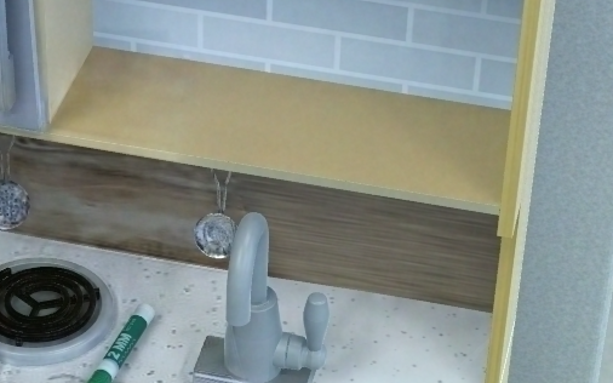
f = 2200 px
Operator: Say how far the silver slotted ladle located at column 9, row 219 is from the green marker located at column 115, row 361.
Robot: 0.6 feet
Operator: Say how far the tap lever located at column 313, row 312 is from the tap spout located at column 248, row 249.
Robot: 0.4 feet
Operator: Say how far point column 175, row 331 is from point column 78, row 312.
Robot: 0.3 feet
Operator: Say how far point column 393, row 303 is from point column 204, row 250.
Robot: 0.6 feet
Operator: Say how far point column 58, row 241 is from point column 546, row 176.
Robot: 1.5 feet
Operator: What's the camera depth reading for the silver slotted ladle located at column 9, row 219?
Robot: 6.3 feet
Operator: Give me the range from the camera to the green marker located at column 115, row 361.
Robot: 6.1 feet
